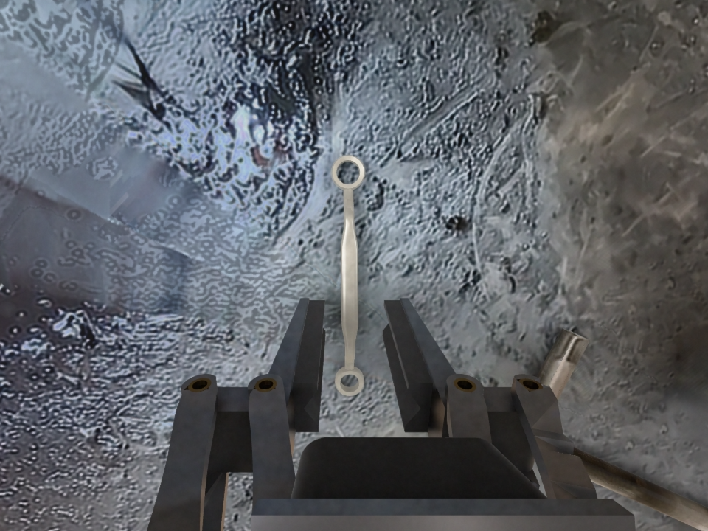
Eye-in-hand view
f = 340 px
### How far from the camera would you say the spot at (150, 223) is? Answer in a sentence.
Seen from the camera, the spot at (150, 223) lies at a depth of 17.4 cm.

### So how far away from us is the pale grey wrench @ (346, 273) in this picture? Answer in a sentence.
The pale grey wrench @ (346, 273) sits 16.7 cm from the camera.

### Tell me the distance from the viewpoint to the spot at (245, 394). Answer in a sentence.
The camera sees the spot at (245, 394) at a depth of 9.7 cm.

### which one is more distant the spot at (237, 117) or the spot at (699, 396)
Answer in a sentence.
Given the spot at (237, 117) and the spot at (699, 396), the farther one from the lens is the spot at (699, 396).

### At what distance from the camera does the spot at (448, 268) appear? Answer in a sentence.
The camera is separated from the spot at (448, 268) by 18.6 cm.

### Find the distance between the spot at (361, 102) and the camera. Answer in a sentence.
The depth at the spot at (361, 102) is 17.1 cm.

